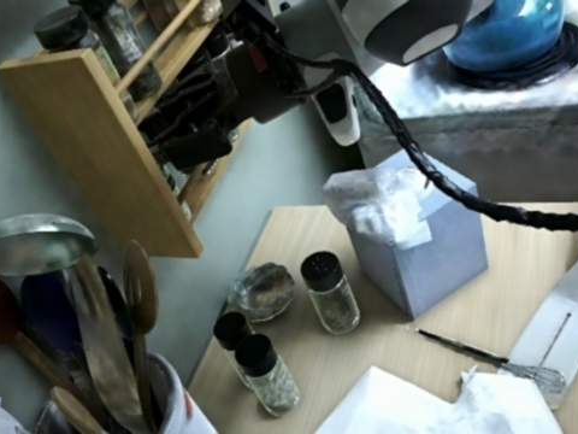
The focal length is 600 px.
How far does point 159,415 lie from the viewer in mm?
563

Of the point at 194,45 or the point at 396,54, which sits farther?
the point at 194,45

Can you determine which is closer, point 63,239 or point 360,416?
point 63,239

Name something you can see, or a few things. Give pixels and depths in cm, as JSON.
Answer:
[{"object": "wooden spice shelf", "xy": [77, 116], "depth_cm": 49.8}, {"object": "reddish-brown spoon", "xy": [3, 308], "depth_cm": 49.6}, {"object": "slotted wooden spoon", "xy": [137, 265], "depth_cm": 49.7}, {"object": "small scalloped dish", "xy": [273, 281], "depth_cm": 80.1}, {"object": "pulled tissue", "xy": [355, 203], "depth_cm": 66.9}, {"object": "ladle", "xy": [33, 242], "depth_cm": 48.9}]

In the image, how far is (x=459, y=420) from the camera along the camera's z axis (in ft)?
1.807

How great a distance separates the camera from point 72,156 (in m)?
0.539

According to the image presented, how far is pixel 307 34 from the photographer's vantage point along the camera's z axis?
498 millimetres

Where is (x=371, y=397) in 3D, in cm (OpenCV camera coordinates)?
(8.2, 17.9, 59.9)

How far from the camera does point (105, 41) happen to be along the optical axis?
52.3cm

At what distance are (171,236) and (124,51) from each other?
0.584 feet

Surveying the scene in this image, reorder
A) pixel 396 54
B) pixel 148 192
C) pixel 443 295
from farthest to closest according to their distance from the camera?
1. pixel 443 295
2. pixel 148 192
3. pixel 396 54

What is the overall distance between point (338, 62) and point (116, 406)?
32.3 cm

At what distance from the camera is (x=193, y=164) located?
0.527 meters

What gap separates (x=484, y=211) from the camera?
1.253ft

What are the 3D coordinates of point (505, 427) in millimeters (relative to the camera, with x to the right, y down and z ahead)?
(187, 182, 528)

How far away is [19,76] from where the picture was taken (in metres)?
0.485

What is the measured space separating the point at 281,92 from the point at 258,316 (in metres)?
0.327

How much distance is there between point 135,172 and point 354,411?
315 millimetres
